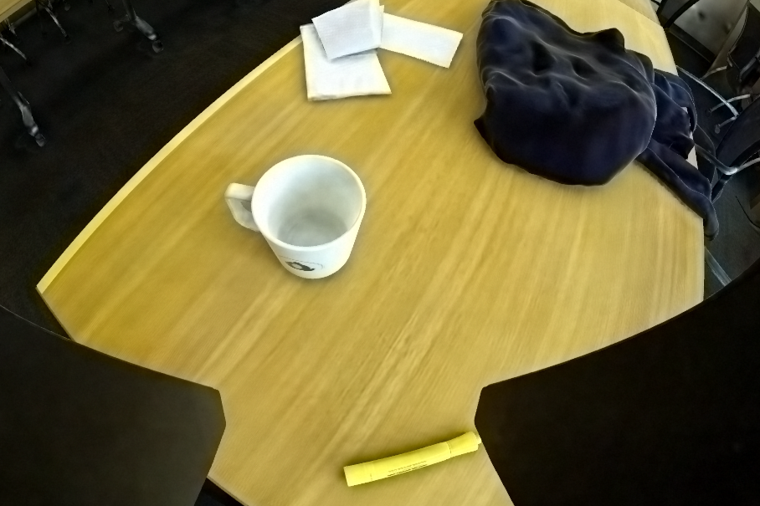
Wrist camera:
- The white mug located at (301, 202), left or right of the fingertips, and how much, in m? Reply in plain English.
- The lateral offset of the white mug located at (301, 202) from the gripper fingertips is 0.040 m to the left.
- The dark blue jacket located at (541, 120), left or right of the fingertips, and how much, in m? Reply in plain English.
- The lateral offset of the dark blue jacket located at (541, 120) from the gripper fingertips is 0.250 m to the right.
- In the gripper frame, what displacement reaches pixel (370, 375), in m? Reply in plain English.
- Measured from the fingertips in the tool frame, pixel (370, 375) lies 0.026 m to the right, 0.145 m down and 0.213 m forward.
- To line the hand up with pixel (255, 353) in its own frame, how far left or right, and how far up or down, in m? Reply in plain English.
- To line the gripper up with pixel (255, 353) in its own frame, it should move 0.080 m to the left and 0.131 m down.
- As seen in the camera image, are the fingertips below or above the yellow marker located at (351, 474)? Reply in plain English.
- The fingertips appear above the yellow marker located at (351, 474) in the camera image.
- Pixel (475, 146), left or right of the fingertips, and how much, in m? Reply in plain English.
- The lateral offset of pixel (475, 146) from the gripper fingertips is 0.175 m to the right.
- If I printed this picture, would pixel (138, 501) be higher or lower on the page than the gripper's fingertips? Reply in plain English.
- In the picture, pixel (138, 501) appears lower than the gripper's fingertips.
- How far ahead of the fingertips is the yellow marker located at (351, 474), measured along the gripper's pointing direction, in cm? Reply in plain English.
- Depth-wise, along the approach, the yellow marker located at (351, 474) lies in front of the fingers by 13.9 cm.
